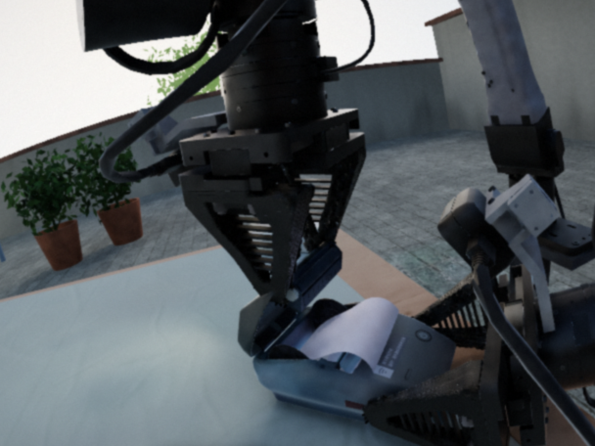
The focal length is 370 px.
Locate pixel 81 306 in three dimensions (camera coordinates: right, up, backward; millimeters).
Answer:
(-316, -123, -475)

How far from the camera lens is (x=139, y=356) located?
33.2 cm

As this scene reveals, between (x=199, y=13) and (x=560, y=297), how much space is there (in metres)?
0.230

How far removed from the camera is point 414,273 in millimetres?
1485

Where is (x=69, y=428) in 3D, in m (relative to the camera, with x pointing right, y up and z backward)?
(-0.185, -0.169, -0.233)

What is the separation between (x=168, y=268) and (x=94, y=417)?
33.4 cm

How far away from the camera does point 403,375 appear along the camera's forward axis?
0.655 feet

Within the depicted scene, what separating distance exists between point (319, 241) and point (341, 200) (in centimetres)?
3.6

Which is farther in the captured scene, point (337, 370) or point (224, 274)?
point (224, 274)

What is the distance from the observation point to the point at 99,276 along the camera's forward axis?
595 millimetres

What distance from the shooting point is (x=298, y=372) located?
21.6 centimetres

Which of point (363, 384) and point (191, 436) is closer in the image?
point (363, 384)

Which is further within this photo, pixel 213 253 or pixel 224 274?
pixel 213 253

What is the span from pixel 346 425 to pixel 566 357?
13.9 cm

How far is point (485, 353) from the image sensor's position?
0.149 metres

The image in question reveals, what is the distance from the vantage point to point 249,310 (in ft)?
0.744

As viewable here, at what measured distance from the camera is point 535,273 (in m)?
0.147
